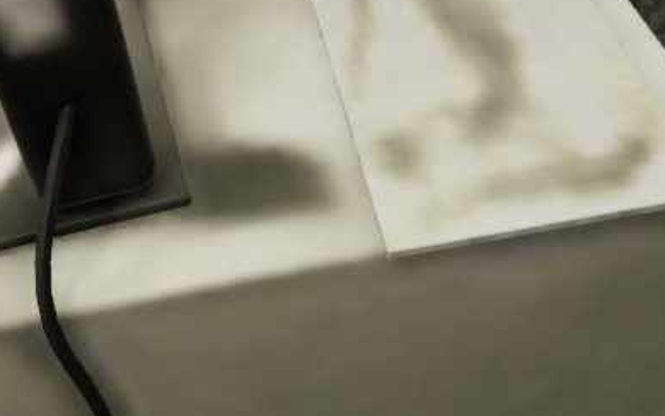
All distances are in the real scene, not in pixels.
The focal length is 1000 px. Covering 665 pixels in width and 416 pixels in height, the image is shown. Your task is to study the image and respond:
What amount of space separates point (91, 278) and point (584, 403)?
0.197m

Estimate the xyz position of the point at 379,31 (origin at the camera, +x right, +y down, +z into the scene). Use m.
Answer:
(0.017, -0.064, 0.364)

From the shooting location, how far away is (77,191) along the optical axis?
0.985 ft

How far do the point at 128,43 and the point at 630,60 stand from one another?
0.178 m

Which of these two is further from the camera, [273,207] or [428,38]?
[428,38]

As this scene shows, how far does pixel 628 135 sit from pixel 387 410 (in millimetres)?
127

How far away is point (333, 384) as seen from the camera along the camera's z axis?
1.116 ft

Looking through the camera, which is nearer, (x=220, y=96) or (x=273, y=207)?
(x=273, y=207)

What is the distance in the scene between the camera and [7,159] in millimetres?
326

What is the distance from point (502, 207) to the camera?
300 millimetres

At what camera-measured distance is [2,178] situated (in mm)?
320

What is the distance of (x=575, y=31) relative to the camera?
1.171 ft

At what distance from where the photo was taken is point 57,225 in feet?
0.997

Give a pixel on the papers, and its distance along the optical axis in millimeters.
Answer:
(541, 144), 318 millimeters

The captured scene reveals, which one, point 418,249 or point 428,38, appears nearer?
point 418,249

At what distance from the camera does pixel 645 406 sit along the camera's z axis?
39.5cm

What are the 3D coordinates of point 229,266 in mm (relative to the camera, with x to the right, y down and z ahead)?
(-30, 17, 295)

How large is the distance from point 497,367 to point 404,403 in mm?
35
